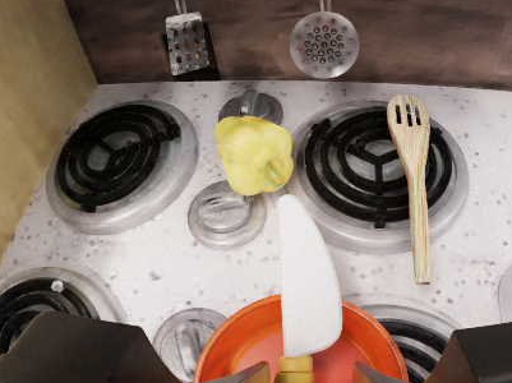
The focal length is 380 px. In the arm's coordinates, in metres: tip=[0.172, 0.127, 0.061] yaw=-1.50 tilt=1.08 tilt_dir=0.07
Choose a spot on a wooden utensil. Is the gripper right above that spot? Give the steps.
Wooden utensil: at (413, 162)
Where the gripper would land: (311, 371)
Gap right in the picture ≈ 0.066 m
Gap up in the picture ≈ 0.132 m
Picture right, in the arm's axes = (cos(yaw), sin(yaw)) = (cos(-1.50), sin(-1.50)) = (0.071, -0.997)
Picture up, in the arm's axes = (-sin(yaw), cos(yaw)) = (0.997, 0.071)
Move = gap right × picture right + gap up × picture up = 0.066 × (0.071, -0.997) + 0.132 × (0.997, 0.071) = (0.136, -0.056) m
Target = tip + move = (0.172, 0.127) + (0.136, -0.056) = (0.308, 0.071) m
Distance to move = √(0.136² + (-0.056)²) = 0.147 m
Lined up (within 0.02 m)? 0.147 ≥ 0.02, so no
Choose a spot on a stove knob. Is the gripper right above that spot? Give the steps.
Stove knob: at (227, 213)
Where the gripper would land: (311, 371)
Gap right in the picture ≈ -0.054 m
Gap up in the picture ≈ 0.101 m
Picture right, in the arm's axes = (cos(yaw), sin(yaw)) = (cos(-1.50), sin(-1.50)) = (0.071, -0.997)
Picture up, in the arm's axes = (-sin(yaw), cos(yaw)) = (0.997, 0.071)
Move = gap right × picture right + gap up × picture up = -0.054 × (0.071, -0.997) + 0.101 × (0.997, 0.071) = (0.097, 0.061) m
Target = tip + move = (0.172, 0.127) + (0.097, 0.061) = (0.269, 0.188) m
Distance to move = √(0.097² + 0.061²) = 0.115 m
Lined up (within 0.02 m)? 0.115 ≥ 0.02, so no
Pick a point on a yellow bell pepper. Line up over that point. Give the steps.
Yellow bell pepper: at (268, 152)
Where the gripper would land: (311, 371)
Gap right in the picture ≈ -0.026 m
Gap up in the picture ≈ 0.125 m
Picture right, in the arm's axes = (cos(yaw), sin(yaw)) = (cos(-1.50), sin(-1.50)) = (0.071, -0.997)
Picture up, in the arm's axes = (-sin(yaw), cos(yaw)) = (0.997, 0.071)
Move = gap right × picture right + gap up × picture up = -0.026 × (0.071, -0.997) + 0.125 × (0.997, 0.071) = (0.123, 0.035) m
Target = tip + move = (0.172, 0.127) + (0.123, 0.035) = (0.295, 0.162) m
Distance to move = √(0.123² + 0.035²) = 0.128 m
Lined up before moving (within 0.02 m)? 0.128 ≥ 0.02, so no
